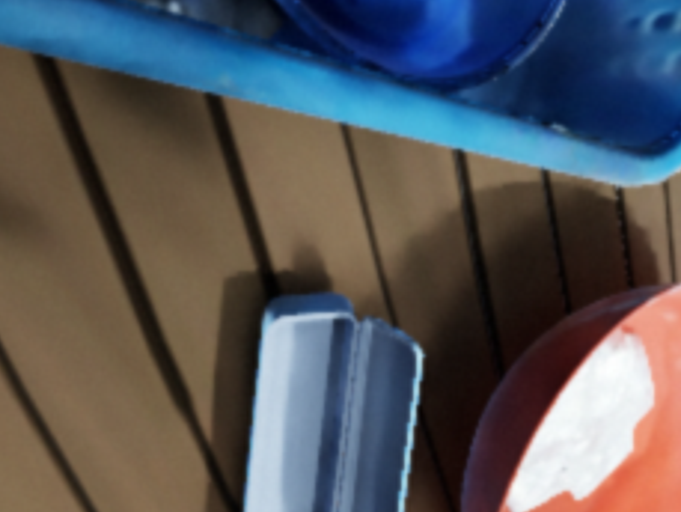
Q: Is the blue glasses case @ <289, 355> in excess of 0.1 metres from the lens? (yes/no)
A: yes
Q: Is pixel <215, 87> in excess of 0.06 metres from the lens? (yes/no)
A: yes
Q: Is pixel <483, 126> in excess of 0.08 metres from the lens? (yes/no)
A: yes
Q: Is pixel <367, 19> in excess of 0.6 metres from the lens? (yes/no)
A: no
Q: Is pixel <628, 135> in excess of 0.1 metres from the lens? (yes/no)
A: yes
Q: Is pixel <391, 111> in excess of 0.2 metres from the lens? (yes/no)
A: no
